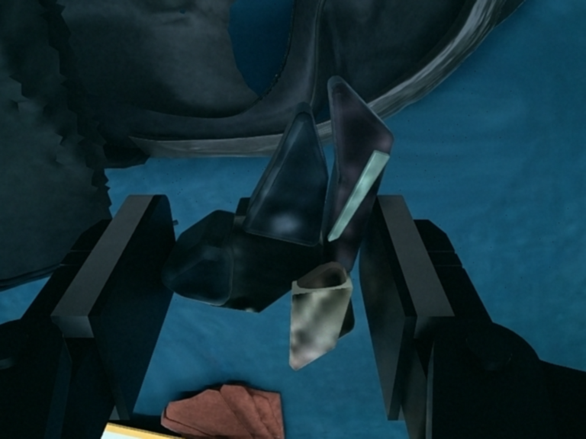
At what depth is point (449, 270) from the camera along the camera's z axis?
76 millimetres

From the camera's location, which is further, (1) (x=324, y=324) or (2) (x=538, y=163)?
(2) (x=538, y=163)

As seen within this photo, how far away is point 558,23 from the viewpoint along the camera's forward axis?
199 millimetres

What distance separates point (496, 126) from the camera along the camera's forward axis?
22.6 cm

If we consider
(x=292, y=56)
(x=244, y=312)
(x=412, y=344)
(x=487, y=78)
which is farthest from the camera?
(x=244, y=312)

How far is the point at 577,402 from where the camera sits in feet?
0.180

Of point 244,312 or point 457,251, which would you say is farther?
point 244,312

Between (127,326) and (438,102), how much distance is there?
194mm

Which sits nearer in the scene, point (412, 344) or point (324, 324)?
point (412, 344)

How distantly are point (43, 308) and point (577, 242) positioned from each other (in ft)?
0.865

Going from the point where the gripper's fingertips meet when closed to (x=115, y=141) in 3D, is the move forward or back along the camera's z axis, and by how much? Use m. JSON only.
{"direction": "forward", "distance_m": 0.129}

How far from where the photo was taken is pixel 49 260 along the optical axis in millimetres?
148

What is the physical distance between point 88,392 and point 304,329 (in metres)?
0.042

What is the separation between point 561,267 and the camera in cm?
26.1

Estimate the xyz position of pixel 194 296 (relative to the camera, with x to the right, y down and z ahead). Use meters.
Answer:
(-0.019, 0.015, 0.090)

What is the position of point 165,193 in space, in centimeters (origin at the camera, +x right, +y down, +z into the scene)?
(-7.6, -1.6, 27.8)

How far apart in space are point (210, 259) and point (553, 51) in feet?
0.635

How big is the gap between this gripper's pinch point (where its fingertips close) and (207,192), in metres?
0.185

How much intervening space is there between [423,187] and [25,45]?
0.192 m

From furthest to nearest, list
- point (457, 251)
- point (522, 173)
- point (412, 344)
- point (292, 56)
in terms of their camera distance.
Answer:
point (457, 251), point (522, 173), point (292, 56), point (412, 344)

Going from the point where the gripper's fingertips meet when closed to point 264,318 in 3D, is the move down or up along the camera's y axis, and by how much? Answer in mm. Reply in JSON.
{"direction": "down", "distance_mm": 63}

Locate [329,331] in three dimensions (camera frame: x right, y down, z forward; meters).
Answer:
(0.007, 0.022, 0.092)

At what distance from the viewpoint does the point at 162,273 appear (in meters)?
0.090

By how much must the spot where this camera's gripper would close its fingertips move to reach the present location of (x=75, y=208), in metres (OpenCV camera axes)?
(-0.063, -0.009, 0.051)

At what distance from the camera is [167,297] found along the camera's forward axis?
94 millimetres

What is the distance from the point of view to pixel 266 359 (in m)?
0.340

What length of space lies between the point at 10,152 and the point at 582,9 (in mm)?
221
